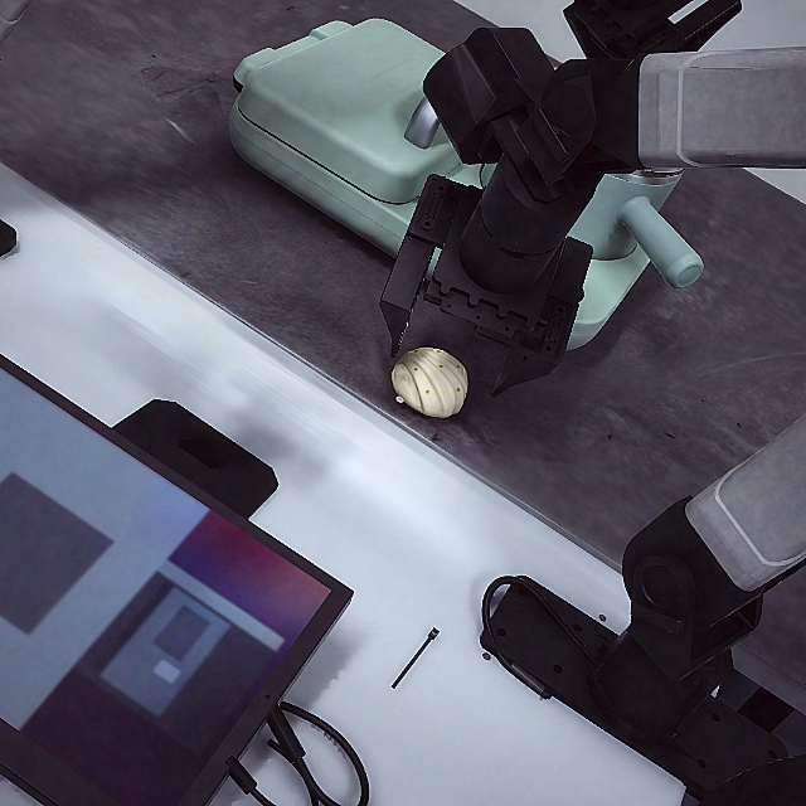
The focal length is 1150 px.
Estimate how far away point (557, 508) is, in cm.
81.4
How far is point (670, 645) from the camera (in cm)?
62.3
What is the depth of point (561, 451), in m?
0.863
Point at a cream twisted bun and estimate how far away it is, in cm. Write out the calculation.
Pixel: (425, 384)
Endpoints: (395, 364), (465, 397)
Size in pixels = √((465 − 395)² + (397 − 364)²) = 77 px
Real size ≈ 5.6 cm
Depth = focal length × real size / size in pixels = 1150 × 5.6 / 77 = 83.6 cm
